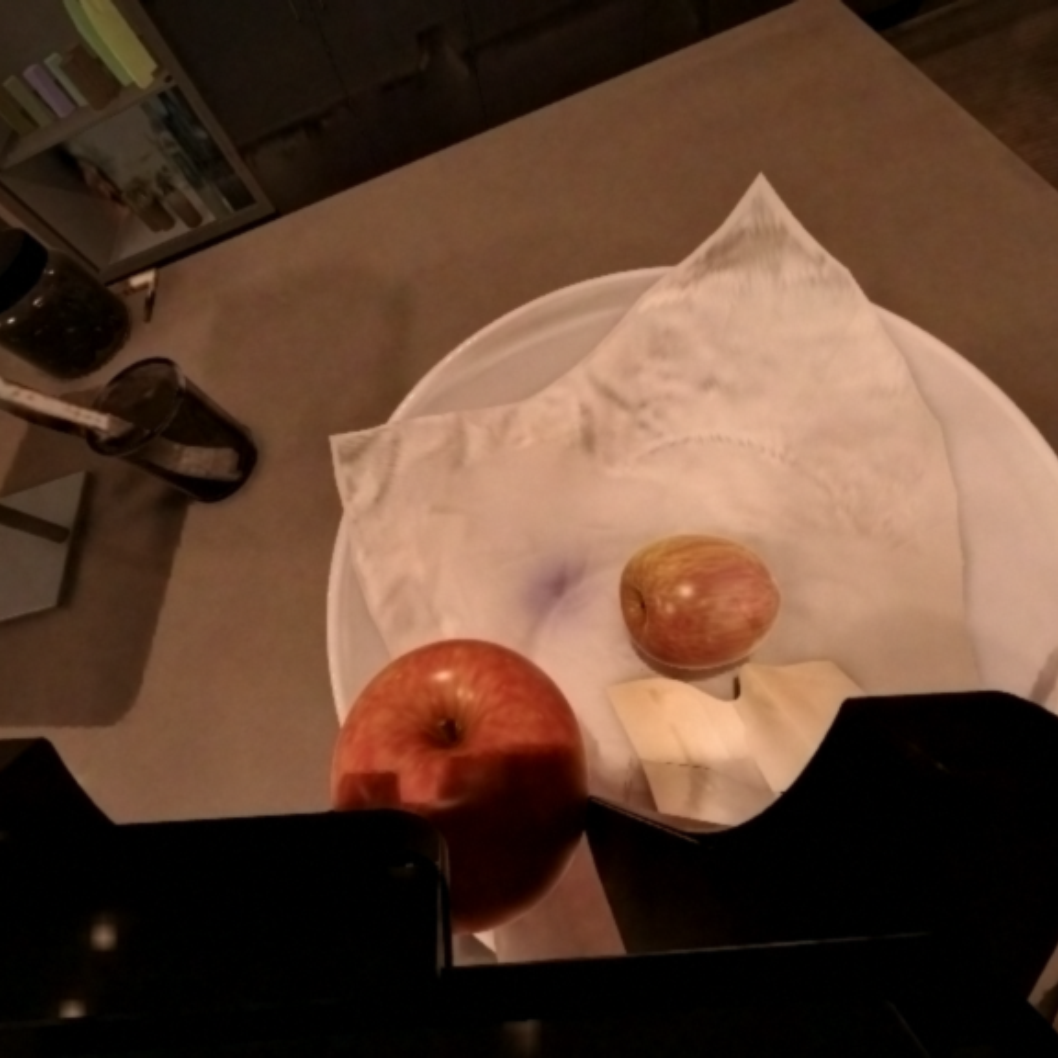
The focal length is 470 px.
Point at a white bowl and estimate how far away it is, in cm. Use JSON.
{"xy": [1036, 559], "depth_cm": 18.0}
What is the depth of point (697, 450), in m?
0.266
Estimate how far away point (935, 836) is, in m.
0.043
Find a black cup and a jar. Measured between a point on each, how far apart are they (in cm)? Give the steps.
Black cup: at (158, 405), depth: about 45.1 cm
Jar: at (4, 298), depth: about 51.7 cm
Gap across the image: about 25.5 cm
Depth gap = 51.7 - 45.1 = 6.6 cm
Total distance = sqrt(gap across the image^2 + depth gap^2) = sqrt(25.5^2 + 6.6^2) = 26.3 cm
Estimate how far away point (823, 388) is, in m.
0.217
